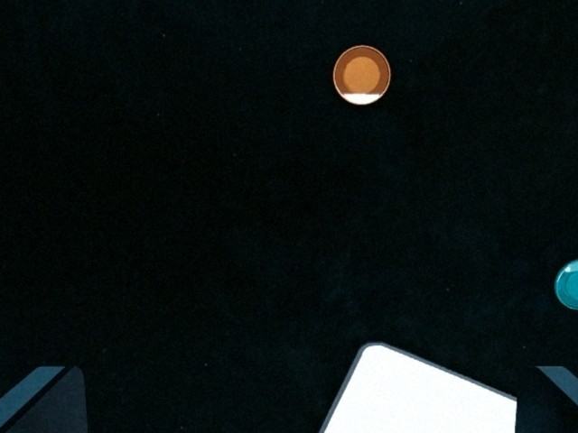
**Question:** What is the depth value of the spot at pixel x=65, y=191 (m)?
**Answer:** 0.279 m

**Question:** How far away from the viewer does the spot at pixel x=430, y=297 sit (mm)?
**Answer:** 289 mm

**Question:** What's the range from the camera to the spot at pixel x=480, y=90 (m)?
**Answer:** 0.268 m

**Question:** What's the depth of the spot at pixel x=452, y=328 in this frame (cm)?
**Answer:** 29.2 cm

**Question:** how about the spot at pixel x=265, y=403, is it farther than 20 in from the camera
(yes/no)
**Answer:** no

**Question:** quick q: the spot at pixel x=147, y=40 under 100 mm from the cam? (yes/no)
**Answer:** no

